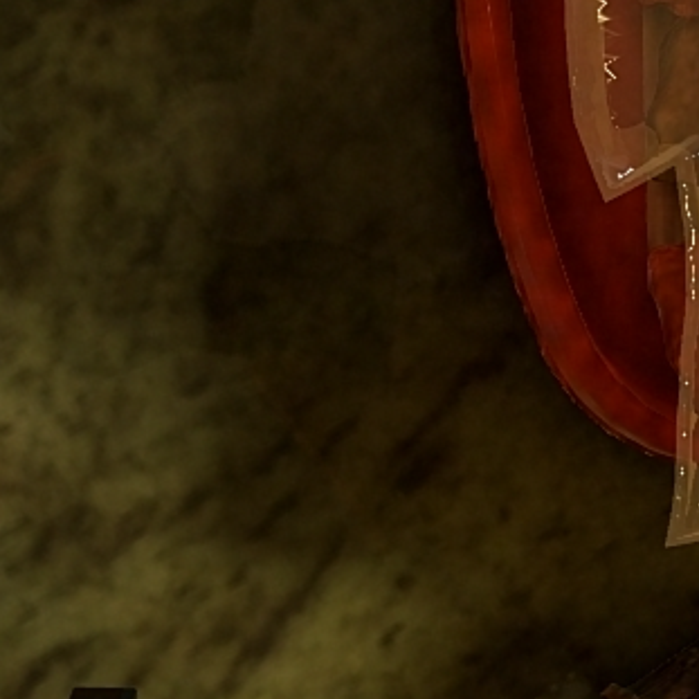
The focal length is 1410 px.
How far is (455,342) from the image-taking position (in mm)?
266

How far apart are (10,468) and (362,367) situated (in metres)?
0.067

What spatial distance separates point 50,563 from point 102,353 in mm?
41

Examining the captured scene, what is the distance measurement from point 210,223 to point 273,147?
17mm

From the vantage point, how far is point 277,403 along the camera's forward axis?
0.260 meters

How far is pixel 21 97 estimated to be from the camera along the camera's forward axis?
0.238m

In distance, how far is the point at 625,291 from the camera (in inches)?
10.52

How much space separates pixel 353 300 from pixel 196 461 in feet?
0.136

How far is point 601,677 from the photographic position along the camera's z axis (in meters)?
0.288

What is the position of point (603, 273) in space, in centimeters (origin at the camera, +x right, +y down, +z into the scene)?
(4.6, -1.4, 26.5)

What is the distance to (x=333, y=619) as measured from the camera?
27.2 centimetres

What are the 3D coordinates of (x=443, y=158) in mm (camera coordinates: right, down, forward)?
(17, -34, 258)

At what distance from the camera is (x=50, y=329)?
0.247 meters

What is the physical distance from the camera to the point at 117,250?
0.812 feet

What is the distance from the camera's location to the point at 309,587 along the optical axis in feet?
0.883

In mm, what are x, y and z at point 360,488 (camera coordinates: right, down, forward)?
(2, 27, 267)
